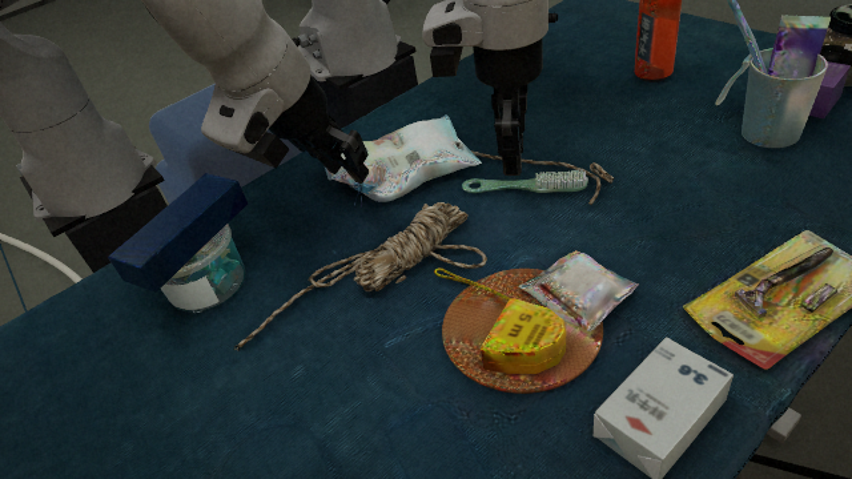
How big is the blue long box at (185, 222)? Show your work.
Physical size ~ 16.2 cm
Opposite edges: (125, 281), (231, 179)
Size in pixels = sqrt((231 - 125)**2 + (281 - 179)**2) = 147 px
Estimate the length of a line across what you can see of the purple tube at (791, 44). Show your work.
Physical size ~ 5.9 cm
Opposite edges: (774, 40), (820, 51)
Size in pixels = sqrt((820 - 774)**2 + (51 - 40)**2) = 47 px
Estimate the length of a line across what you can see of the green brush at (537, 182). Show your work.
Physical size ~ 16.1 cm
Opposite edges: (462, 186), (588, 180)
Size in pixels = sqrt((588 - 462)**2 + (186 - 180)**2) = 126 px
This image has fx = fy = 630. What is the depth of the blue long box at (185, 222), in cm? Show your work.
Distance = focal length * physical size / size in pixels = 630 * 16.2 / 147 = 69.4 cm
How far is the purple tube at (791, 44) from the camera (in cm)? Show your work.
Distance = focal length * physical size / size in pixels = 630 * 5.9 / 47 = 79.1 cm
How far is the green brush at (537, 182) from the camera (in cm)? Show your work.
Distance = focal length * physical size / size in pixels = 630 * 16.1 / 126 = 80.5 cm
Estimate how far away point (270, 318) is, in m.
0.698
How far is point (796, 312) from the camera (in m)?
0.607
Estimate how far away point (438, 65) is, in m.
0.668
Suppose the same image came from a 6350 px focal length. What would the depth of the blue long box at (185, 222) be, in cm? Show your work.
Distance = focal length * physical size / size in pixels = 6350 * 16.2 / 147 = 699.8 cm
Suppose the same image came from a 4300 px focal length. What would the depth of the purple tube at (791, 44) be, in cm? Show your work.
Distance = focal length * physical size / size in pixels = 4300 * 5.9 / 47 = 539.8 cm
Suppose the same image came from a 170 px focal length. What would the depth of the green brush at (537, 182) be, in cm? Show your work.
Distance = focal length * physical size / size in pixels = 170 * 16.1 / 126 = 21.7 cm
